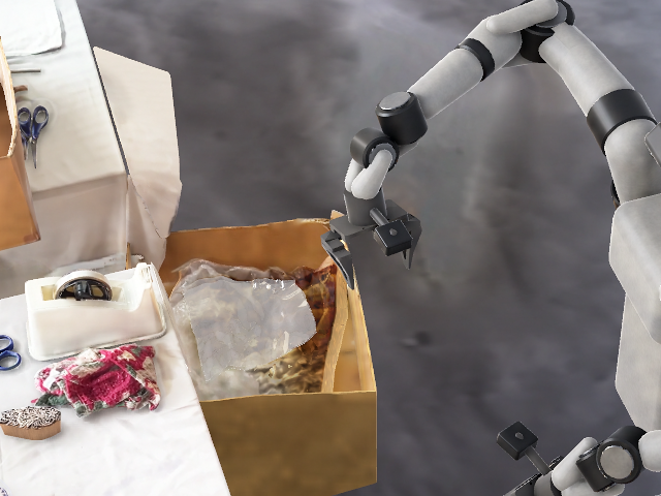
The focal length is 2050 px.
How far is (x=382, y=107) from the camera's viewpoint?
2.92m

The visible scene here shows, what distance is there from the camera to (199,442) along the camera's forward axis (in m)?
3.10

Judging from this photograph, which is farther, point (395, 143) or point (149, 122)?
point (149, 122)

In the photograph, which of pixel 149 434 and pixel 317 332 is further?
pixel 317 332

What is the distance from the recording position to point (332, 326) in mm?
3595

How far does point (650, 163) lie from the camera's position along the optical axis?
2885 mm

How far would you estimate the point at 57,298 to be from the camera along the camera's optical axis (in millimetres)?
3184

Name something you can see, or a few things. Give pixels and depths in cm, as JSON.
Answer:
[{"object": "cream tape dispenser", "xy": [106, 308], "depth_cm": 318.5}, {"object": "translucent plastic sheet", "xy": [210, 366], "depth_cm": 355.2}, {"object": "blue scissors", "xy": [25, 124], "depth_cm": 358.5}, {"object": "clear plastic packaging", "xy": [231, 318], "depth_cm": 356.0}, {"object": "carved wooden printing block", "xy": [46, 420], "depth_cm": 309.6}, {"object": "red floral cloth", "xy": [102, 389], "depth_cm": 314.2}]

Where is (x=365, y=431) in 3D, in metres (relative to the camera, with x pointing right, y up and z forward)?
(0.059, -0.314, 3.506)

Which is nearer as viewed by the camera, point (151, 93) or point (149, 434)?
point (149, 434)

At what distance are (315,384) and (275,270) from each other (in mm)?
235

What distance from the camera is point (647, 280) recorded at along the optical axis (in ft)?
9.33

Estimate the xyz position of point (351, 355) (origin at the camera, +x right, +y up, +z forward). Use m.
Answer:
(0.040, -0.204, 3.871)

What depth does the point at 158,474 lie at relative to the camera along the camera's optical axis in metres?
3.06

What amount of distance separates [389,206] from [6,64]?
0.75 m

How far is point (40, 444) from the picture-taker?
310.2cm

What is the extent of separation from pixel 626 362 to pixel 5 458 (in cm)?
95.1

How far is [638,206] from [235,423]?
0.87 meters
